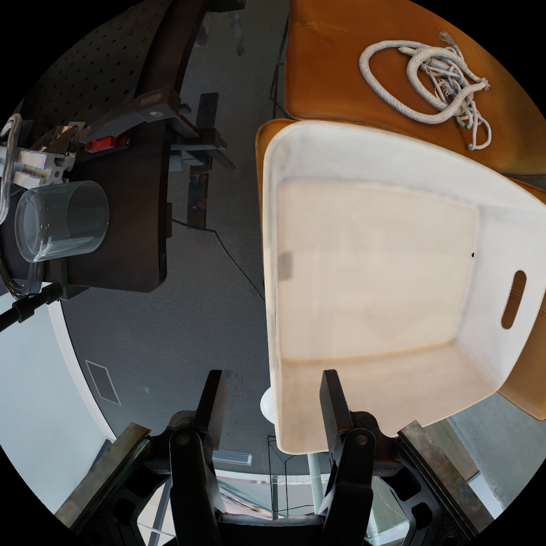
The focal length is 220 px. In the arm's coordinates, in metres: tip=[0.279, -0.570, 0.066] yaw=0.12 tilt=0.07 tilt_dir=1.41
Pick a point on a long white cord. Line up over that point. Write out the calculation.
Long white cord: at (471, 147)
Spot straight below the gripper: (273, 350)
Error right in the image ≈ 0.311 m
Error up in the image ≈ 0.228 m
Image right, in the arm's axes = (cos(yaw), sin(yaw)) = (cos(0.12), sin(0.12)) = (0.993, 0.120)
Image up, in the arm's axes = (-sin(yaw), cos(yaw)) = (-0.120, 0.993)
Move = error right × image right + error up × image up = 0.311 × (0.993, 0.120) + 0.228 × (-0.120, 0.993) = (0.281, 0.264) m
Target = tip + move = (0.279, -0.570) + (0.281, 0.264) = (0.560, -0.306) m
Distance to move = √(0.281² + 0.264²) = 0.386 m
Lined up to begin with (within 0.02 m)? 0.386 ≥ 0.02, so no
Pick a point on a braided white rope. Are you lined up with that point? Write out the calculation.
Braided white rope: at (363, 66)
Spot straight below the gripper: (273, 350)
Error right in the image ≈ 0.128 m
Error up in the image ≈ 0.323 m
Image right, in the arm's axes = (cos(yaw), sin(yaw)) = (cos(0.12), sin(0.12)) = (0.993, 0.120)
Image up, in the arm's axes = (-sin(yaw), cos(yaw)) = (-0.120, 0.993)
Move = error right × image right + error up × image up = 0.128 × (0.993, 0.120) + 0.323 × (-0.120, 0.993) = (0.088, 0.336) m
Target = tip + move = (0.279, -0.570) + (0.088, 0.336) = (0.367, -0.234) m
Distance to move = √(0.088² + 0.336²) = 0.347 m
Lined up (within 0.02 m)? 0.347 ≥ 0.02, so no
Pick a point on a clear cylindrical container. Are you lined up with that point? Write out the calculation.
Clear cylindrical container: at (43, 216)
Spot straight below the gripper: (273, 350)
Error right in the image ≈ -0.166 m
Error up in the image ≈ 0.103 m
Image right, in the arm's axes = (cos(yaw), sin(yaw)) = (cos(0.12), sin(0.12)) = (0.993, 0.120)
Image up, in the arm's axes = (-sin(yaw), cos(yaw)) = (-0.120, 0.993)
Move = error right × image right + error up × image up = -0.166 × (0.993, 0.120) + 0.103 × (-0.120, 0.993) = (-0.177, 0.082) m
Target = tip + move = (0.279, -0.570) + (-0.177, 0.082) = (0.102, -0.488) m
Distance to move = √((-0.177)² + 0.082²) = 0.195 m
Lined up (within 0.02 m)? 0.195 ≥ 0.02, so no
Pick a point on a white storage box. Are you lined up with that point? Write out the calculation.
White storage box: at (438, 253)
Spot straight below the gripper: (273, 350)
Error right in the image ≈ 0.258 m
Error up in the image ≈ 0.045 m
Image right, in the arm's axes = (cos(yaw), sin(yaw)) = (cos(0.12), sin(0.12)) = (0.993, 0.120)
Image up, in the arm's axes = (-sin(yaw), cos(yaw)) = (-0.120, 0.993)
Move = error right × image right + error up × image up = 0.258 × (0.993, 0.120) + 0.045 × (-0.120, 0.993) = (0.251, 0.076) m
Target = tip + move = (0.279, -0.570) + (0.251, 0.076) = (0.530, -0.494) m
Distance to move = √(0.251² + 0.076²) = 0.262 m
Lined up (within 0.02 m)? 0.262 ≥ 0.02, so no
